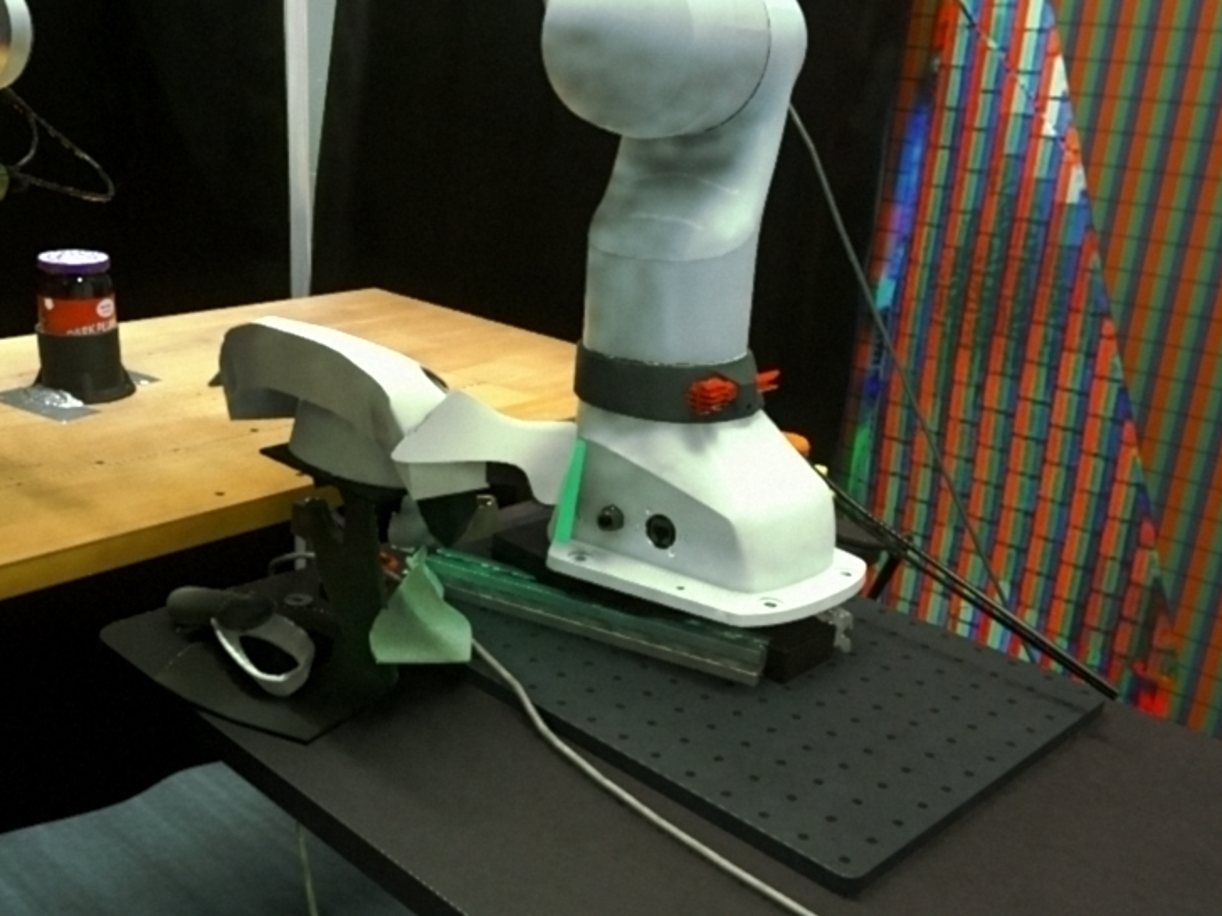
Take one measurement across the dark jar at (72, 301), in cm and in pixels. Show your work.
Physical size ≈ 7.0 cm
Edge pixels: (39, 301), (113, 301)
Size in the image = 113 - 39 = 74 px
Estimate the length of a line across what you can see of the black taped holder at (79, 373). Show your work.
Physical size ≈ 8.8 cm
Edge pixels: (72, 334), (72, 420)
Size in the image = 420 - 334 = 86 px
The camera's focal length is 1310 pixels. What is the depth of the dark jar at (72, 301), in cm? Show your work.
Distance from the camera = focal length · physical size / size in the image = 1310 · 7.0 / 74 = 123.9 cm
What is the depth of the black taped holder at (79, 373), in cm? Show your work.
Distance from the camera = focal length · physical size / size in the image = 1310 · 8.8 / 86 = 134.0 cm
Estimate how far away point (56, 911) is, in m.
1.883
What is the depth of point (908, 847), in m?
0.685
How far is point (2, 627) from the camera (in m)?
1.927
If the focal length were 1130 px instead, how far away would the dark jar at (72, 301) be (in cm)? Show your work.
Distance from the camera = focal length · physical size / size in the image = 1130 · 7.0 / 74 = 106.9 cm
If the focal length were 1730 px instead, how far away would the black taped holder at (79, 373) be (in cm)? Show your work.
Distance from the camera = focal length · physical size / size in the image = 1730 · 8.8 / 86 = 177.0 cm
